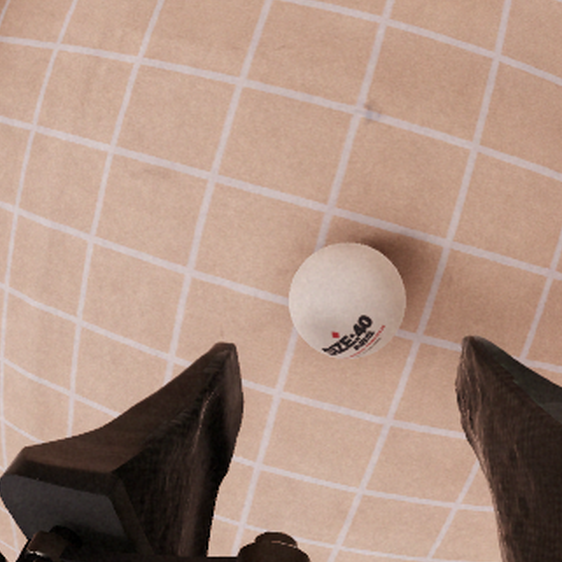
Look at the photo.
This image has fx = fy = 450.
Prompt: What distance is the white table tennis ball at (356, 307) from the camera at?
A: 24.5 cm
B: 83.6 cm
C: 13.3 cm
D: 45.3 cm
Response: C

Prompt: What distance is the surface at (261, 231) from the camera at?
A: 5.9 cm
B: 17.3 cm
C: 29.6 cm
D: 10.1 cm
Response: B

Prompt: What distance is the surface at (408, 156) from the camera at?
A: 26.4 cm
B: 43.8 cm
C: 72.5 cm
D: 15.9 cm
Response: D

